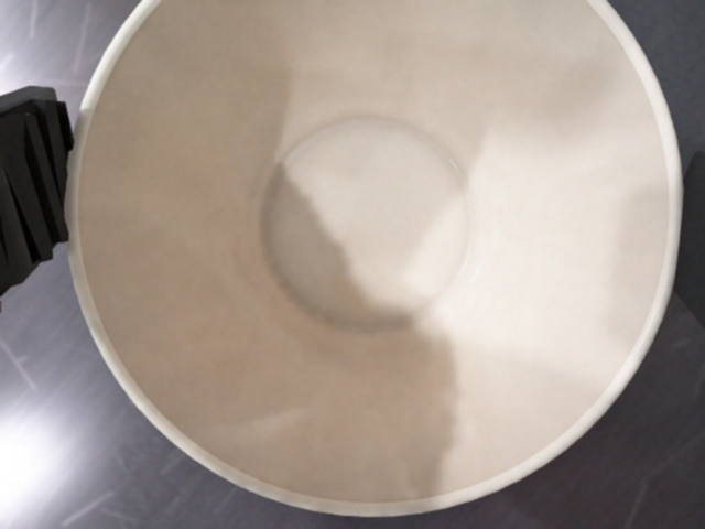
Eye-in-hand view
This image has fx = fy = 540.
- How far off is the small cream bowl seen at column 268, row 197 from whoever took this picture?
- 12.4 centimetres
- For this photo, is pixel column 389, row 259 or pixel column 174, row 300 closer to the camera?
- pixel column 174, row 300
- Camera distance of pixel column 456, row 385?
- 10.7 centimetres
- Range to pixel column 181, row 168?
- 10.5 centimetres
- Quick one: depth of pixel column 304, row 55?
- 10.9 centimetres
- How far away from the viewer does pixel column 414, row 470 sit?
- 8.9 centimetres
- How far does pixel column 467, row 410 lie from the point of view of this shot?
- 9.9 centimetres
